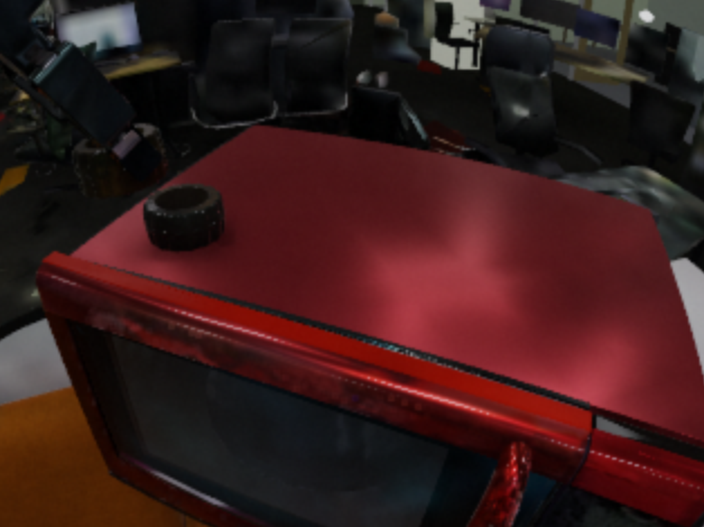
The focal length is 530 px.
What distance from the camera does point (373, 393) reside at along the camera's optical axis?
272mm

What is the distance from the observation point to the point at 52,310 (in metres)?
0.348

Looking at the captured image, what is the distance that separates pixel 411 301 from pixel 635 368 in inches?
5.88

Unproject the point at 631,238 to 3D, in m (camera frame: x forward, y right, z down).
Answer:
(0.439, 0.255, -0.032)

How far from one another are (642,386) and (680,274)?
833 mm

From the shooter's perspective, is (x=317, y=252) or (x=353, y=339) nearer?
(x=353, y=339)

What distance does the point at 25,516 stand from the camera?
2.500 ft

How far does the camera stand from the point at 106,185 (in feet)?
0.989

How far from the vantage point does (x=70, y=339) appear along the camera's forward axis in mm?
361

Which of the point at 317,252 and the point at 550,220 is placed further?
the point at 550,220

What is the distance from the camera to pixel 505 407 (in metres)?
0.260

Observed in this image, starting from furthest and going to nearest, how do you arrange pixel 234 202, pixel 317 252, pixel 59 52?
pixel 234 202
pixel 317 252
pixel 59 52

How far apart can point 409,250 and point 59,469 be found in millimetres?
802

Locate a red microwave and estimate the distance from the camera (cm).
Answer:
[384,348], 28.9 cm

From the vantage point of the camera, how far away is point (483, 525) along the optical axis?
24.8cm

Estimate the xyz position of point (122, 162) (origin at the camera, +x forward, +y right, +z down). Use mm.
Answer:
(288, -132, -64)

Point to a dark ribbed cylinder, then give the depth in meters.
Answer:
(187, 205), 0.394 meters

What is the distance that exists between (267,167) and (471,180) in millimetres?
196

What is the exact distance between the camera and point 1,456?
0.767m
